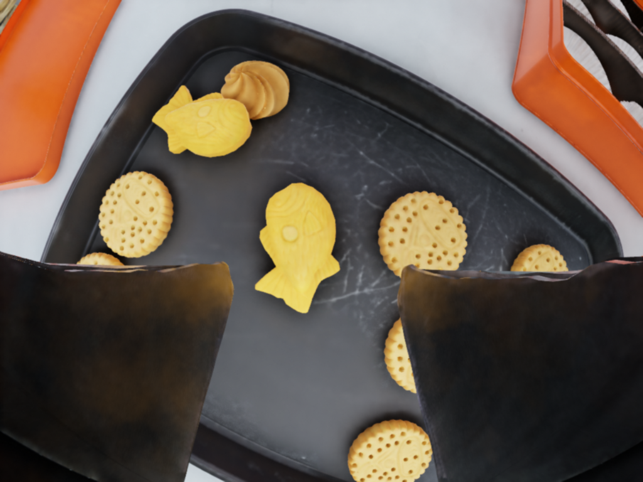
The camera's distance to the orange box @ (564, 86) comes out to 13.5 centimetres.
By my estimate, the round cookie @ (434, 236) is 15.0 centimetres from the camera.
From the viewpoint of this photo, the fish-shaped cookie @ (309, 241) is 13.9 centimetres away.
